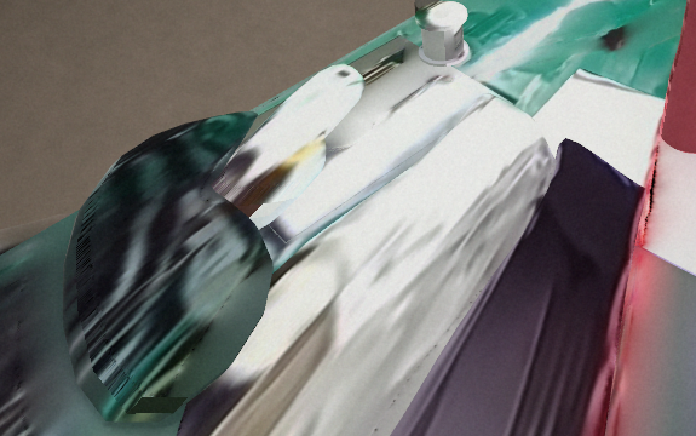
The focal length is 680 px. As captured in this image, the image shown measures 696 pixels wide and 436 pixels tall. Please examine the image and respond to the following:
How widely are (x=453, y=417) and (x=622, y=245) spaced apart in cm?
25.6

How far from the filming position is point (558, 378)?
0.60 m

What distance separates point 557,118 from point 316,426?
19.23 inches

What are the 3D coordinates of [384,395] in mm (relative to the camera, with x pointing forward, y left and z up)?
(615, -33, -158)

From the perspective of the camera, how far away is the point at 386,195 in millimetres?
789

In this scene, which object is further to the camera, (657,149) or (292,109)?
(292,109)

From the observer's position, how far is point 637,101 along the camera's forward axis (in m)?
0.84

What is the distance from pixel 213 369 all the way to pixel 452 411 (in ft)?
0.73

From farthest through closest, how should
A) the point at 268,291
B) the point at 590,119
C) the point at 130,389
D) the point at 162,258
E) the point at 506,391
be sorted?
the point at 590,119
the point at 162,258
the point at 268,291
the point at 130,389
the point at 506,391

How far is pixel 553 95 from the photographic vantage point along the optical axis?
34.61 inches

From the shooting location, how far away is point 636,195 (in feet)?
2.38

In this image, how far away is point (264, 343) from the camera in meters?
0.68

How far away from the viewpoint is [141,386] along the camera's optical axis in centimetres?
65.4

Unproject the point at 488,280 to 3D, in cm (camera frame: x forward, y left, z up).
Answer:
(68.4, -14.2, -6.3)

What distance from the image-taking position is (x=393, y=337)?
65.4 centimetres

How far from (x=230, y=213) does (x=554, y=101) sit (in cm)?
43.7

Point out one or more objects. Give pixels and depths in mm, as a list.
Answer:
- white spool [448,44]: 946 mm
- dark purple bag [484,419]: 582 mm

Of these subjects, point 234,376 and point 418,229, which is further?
point 418,229
